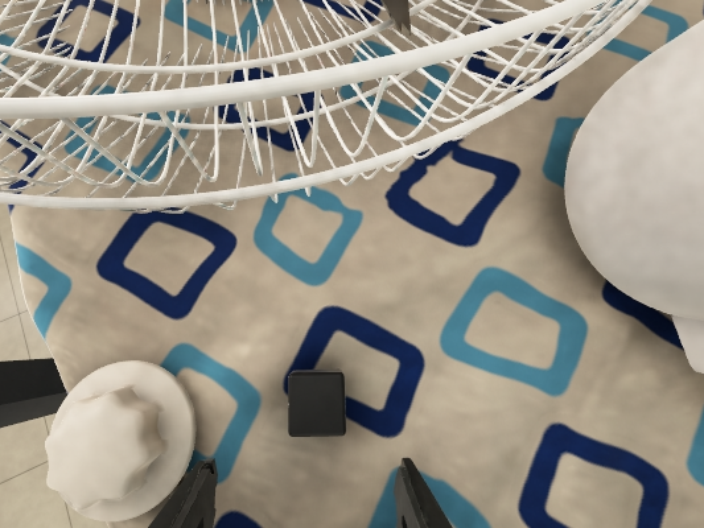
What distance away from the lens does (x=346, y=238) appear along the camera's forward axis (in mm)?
144

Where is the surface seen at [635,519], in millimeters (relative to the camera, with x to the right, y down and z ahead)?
(106, 97, 132)

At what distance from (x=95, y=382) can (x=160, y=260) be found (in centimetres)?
5.6

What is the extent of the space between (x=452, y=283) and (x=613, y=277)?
2.27 inches

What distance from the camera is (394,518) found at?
0.406 feet

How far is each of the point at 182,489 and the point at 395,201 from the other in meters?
0.132

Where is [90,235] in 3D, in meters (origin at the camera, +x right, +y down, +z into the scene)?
(-0.124, -0.014, 0.139)

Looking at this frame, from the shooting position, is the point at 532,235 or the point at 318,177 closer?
the point at 318,177

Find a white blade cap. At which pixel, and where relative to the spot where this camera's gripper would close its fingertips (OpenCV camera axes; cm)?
(139,460), offset (-5.8, -0.1, 0.1)

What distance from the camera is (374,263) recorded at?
139 mm

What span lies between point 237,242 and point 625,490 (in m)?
0.189

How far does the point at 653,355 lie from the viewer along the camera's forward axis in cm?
14.7

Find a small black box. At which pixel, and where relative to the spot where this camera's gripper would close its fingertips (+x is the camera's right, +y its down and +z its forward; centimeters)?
(308, 412), offset (0.0, -1.5, 1.0)

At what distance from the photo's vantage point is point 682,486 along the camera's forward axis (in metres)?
0.137

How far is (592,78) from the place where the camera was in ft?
0.572

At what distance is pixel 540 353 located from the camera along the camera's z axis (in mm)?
141

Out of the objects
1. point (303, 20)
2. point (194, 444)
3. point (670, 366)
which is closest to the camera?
point (194, 444)

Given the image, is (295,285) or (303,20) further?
(303,20)

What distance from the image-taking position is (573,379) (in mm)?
140
